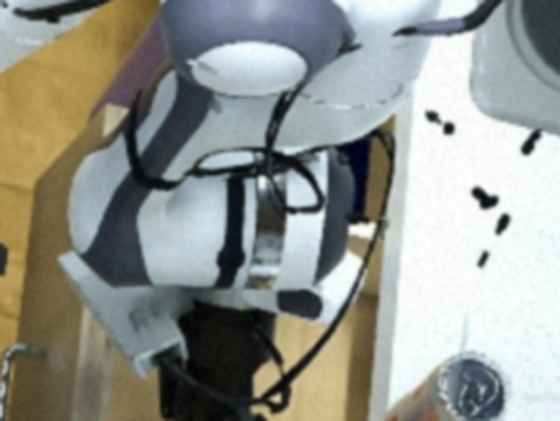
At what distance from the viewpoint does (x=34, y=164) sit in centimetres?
526.2

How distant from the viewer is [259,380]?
175.52 inches

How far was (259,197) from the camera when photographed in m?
4.04

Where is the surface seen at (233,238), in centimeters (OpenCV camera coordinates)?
(-3.0, 1.8, 403.1)

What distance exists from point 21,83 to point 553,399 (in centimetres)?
103.5

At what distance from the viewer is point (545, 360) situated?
437.3 cm

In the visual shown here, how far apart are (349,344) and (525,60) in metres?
0.24

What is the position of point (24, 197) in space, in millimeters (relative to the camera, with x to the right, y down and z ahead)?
(-214, -11, 5247)

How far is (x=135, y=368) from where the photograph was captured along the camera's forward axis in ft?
13.52

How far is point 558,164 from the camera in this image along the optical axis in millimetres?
4435

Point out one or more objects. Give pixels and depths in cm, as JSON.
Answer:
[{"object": "silver soda can", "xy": [458, 388], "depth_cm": 422.0}]

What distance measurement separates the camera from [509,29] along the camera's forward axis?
14.625ft

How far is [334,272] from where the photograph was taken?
4175 mm

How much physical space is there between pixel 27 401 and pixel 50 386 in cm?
5.1
